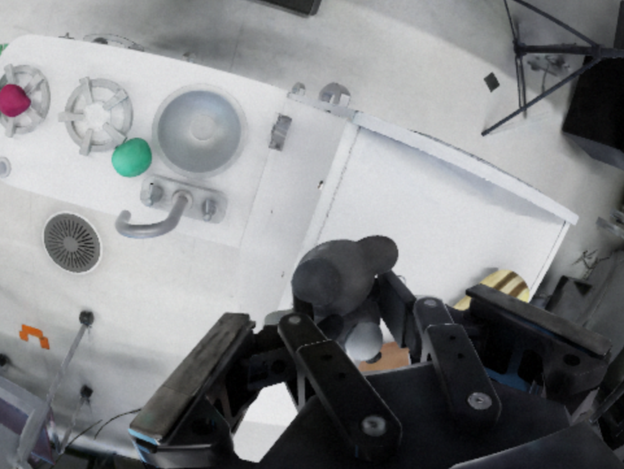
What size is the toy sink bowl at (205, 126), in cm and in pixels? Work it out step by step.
Actual size: about 16.5 cm
Opposite edges: (151, 131), (247, 131)
Size in the image = 247 - 151 = 96 px
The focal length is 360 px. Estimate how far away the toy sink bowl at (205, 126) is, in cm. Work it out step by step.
Distance from the camera = focal length * actual size / size in the image = 360 * 16.5 / 96 = 61.9 cm
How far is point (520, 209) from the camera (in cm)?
26.2
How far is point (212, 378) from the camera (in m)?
0.09
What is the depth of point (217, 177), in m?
0.62
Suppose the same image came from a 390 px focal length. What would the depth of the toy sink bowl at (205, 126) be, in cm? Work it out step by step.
Distance from the camera = focal length * actual size / size in the image = 390 * 16.5 / 96 = 67.0 cm
